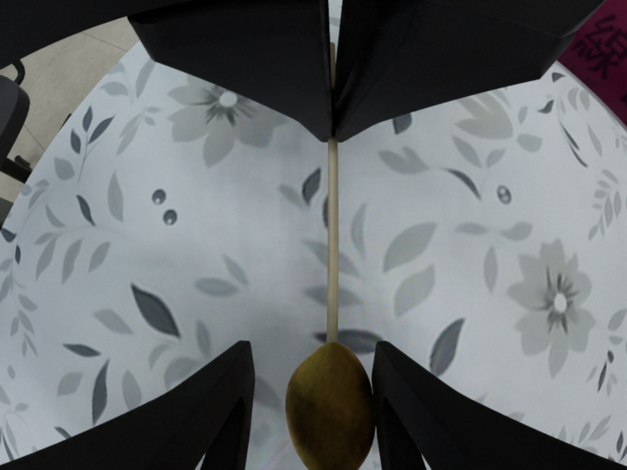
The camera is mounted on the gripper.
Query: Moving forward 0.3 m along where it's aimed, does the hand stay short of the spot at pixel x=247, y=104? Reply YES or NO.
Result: NO
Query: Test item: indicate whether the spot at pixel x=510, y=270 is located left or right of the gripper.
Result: Right
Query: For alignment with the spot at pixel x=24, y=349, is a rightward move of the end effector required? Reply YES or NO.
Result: NO
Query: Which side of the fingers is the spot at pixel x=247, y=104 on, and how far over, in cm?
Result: Left 3.7 cm
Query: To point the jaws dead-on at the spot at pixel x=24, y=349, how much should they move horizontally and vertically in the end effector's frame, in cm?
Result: Left 18.7 cm; down 5.5 cm
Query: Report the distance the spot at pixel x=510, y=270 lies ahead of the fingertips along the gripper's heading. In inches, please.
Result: Roughly 2.5 in
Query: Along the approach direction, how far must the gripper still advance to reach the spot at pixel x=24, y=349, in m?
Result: Roughly 0.034 m
